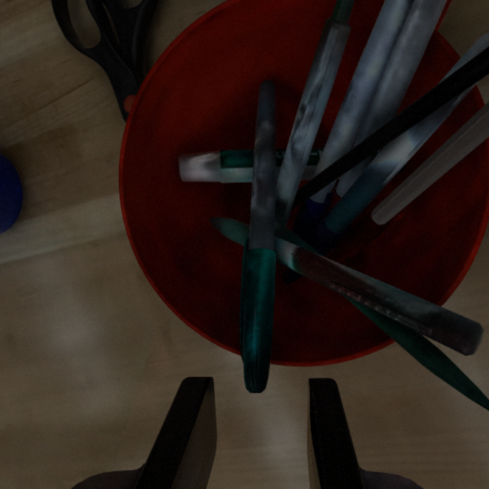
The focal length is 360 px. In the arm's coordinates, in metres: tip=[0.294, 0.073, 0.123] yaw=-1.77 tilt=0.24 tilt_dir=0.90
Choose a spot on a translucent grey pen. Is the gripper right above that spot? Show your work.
Translucent grey pen: at (453, 337)
Spot straight below the gripper: (308, 310)
Offset right in the image ≈ 0.051 m
Offset up in the image ≈ 0.014 m, after correcting for the viewing angle (in raw pixels, the point is below the landing spot)
Image right, in the arm's axes = (cos(yaw), sin(yaw)) = (cos(-1.77), sin(-1.77)) = (-0.198, -0.980)
Image up, in the arm's axes = (-sin(yaw), cos(yaw)) = (0.980, -0.198)
Move = offset right * image right + offset up * image up = 0.051 * (-0.198, -0.980) + 0.014 * (0.980, -0.198) = (0.004, -0.053) m
Target = tip + move = (0.294, 0.073) + (0.004, -0.053) = (0.298, 0.020) m
Distance to move = sqrt(0.004^2 + (-0.053)^2) = 0.053 m
Lined up (within 0.02 m)? 0.053 >= 0.02, so no
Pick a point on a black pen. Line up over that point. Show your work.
Black pen: at (437, 98)
Spot straight below the gripper: (308, 310)
Offset right in the image ≈ 0.046 m
Offset up in the image ≈ 0.084 m
Image right, in the arm's axes = (cos(yaw), sin(yaw)) = (cos(-1.77), sin(-1.77)) = (-0.198, -0.980)
Image up, in the arm's axes = (-sin(yaw), cos(yaw)) = (0.980, -0.198)
Move = offset right * image right + offset up * image up = 0.046 * (-0.198, -0.980) + 0.084 * (0.980, -0.198) = (0.073, -0.062) m
Target = tip + move = (0.294, 0.073) + (0.073, -0.062) = (0.367, 0.011) m
Distance to move = sqrt(0.073^2 + (-0.062)^2) = 0.096 m
Already lined up (within 0.02 m)? 0.096 >= 0.02, so no
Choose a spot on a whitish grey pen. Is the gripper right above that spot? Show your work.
Whitish grey pen: at (310, 113)
Spot straight below the gripper: (308, 310)
Offset right in the image ≈ 0.006 m
Offset up in the image ≈ 0.086 m
Image right, in the arm's axes = (cos(yaw), sin(yaw)) = (cos(-1.77), sin(-1.77)) = (-0.198, -0.980)
Image up, in the arm's axes = (-sin(yaw), cos(yaw)) = (0.980, -0.198)
Move = offset right * image right + offset up * image up = 0.006 * (-0.198, -0.980) + 0.086 * (0.980, -0.198) = (0.083, -0.023) m
Target = tip + move = (0.294, 0.073) + (0.083, -0.023) = (0.377, 0.050) m
Distance to move = sqrt(0.083^2 + (-0.023)^2) = 0.086 m
Lined up (within 0.02 m)? 0.086 >= 0.02, so no
